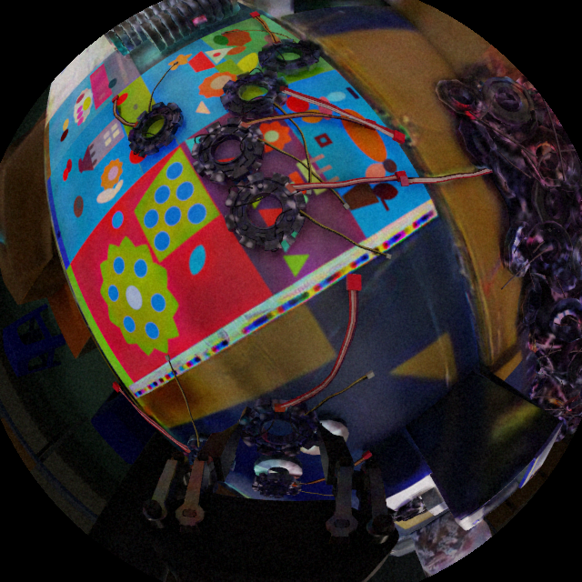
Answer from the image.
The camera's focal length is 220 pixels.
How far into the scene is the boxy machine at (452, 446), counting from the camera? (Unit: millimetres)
134
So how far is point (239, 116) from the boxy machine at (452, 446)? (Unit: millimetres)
371
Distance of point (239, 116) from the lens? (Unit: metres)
0.149
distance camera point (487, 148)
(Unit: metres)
0.127
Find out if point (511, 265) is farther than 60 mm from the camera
Yes
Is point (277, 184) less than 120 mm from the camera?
No
